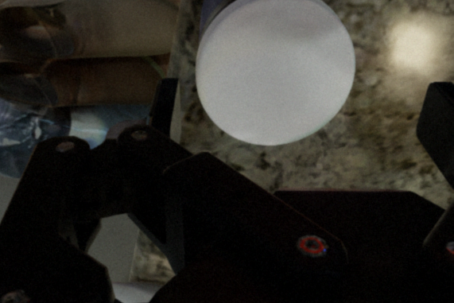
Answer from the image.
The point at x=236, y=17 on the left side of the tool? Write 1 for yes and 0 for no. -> 1
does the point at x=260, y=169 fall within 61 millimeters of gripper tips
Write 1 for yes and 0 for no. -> 0
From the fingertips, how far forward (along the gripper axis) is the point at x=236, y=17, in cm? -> 1.0 centimeters
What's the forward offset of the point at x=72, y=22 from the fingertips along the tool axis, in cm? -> 36.3 centimeters
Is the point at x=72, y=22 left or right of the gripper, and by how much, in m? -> left: 0.205 meters
